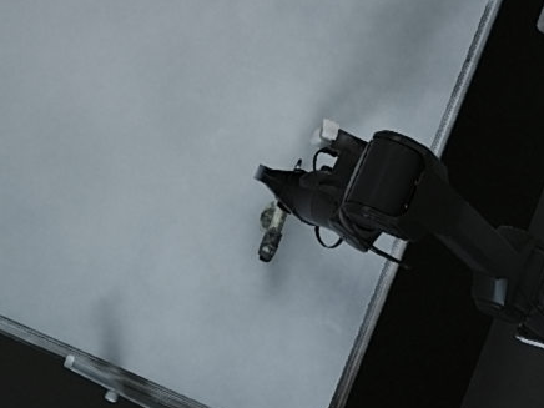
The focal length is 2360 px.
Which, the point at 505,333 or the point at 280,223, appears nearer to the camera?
the point at 280,223

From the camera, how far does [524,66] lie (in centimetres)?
346.8

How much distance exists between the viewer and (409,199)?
2.530 metres

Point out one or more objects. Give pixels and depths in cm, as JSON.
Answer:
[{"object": "whiteboard marker", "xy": [268, 248], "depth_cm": 293.0}]

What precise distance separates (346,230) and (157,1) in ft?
1.386

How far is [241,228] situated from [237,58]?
0.215 metres

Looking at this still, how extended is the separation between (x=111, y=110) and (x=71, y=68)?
7.3 cm

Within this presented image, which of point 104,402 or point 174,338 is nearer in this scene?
point 174,338

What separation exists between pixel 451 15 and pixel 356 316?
0.416m

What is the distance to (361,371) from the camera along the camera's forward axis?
3301mm

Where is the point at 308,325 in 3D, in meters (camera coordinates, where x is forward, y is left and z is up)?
(3.013, -0.047, -0.154)

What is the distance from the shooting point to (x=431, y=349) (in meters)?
3.429

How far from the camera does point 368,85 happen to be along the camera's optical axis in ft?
10.001

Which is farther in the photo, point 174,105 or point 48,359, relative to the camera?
point 48,359

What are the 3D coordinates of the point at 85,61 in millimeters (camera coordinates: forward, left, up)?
(2892, 228, 174)

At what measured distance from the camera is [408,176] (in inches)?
97.69

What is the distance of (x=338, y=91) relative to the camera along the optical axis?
9.944 ft

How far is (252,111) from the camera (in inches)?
117.40
